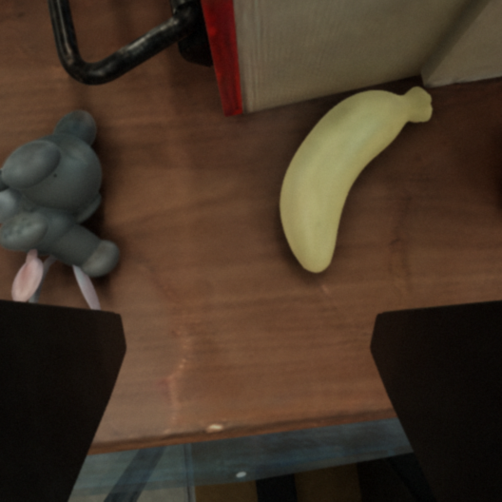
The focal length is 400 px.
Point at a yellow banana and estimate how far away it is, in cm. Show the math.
Position in the image: (304, 187)
Edge pixels: (288, 243), (391, 93)
Size in the image = sqrt((391 - 288)**2 + (243 - 93)**2) = 182 px
Real size ~ 7.8 cm
Distance = focal length * real size / size in the image = 400 * 7.8 / 182 = 17.1 cm
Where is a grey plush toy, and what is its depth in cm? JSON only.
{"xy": [52, 216], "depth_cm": 16.5}
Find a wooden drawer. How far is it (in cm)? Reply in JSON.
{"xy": [295, 28], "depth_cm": 13.5}
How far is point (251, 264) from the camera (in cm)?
18.6
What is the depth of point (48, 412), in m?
0.061
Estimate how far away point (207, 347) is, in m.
0.182
